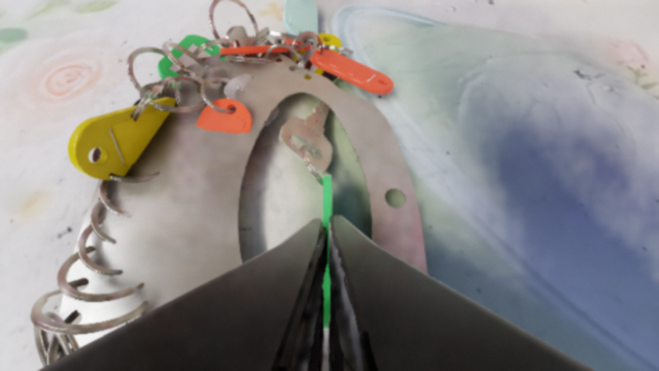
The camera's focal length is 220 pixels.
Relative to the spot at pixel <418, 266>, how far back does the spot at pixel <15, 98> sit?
4.3 cm
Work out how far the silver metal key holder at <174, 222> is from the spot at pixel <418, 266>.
8.9 cm
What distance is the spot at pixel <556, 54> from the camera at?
13.4 cm
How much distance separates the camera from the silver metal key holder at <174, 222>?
7.8 cm
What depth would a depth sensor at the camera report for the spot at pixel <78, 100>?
12.2 cm
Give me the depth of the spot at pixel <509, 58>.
13.3 cm
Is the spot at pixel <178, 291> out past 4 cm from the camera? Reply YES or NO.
YES
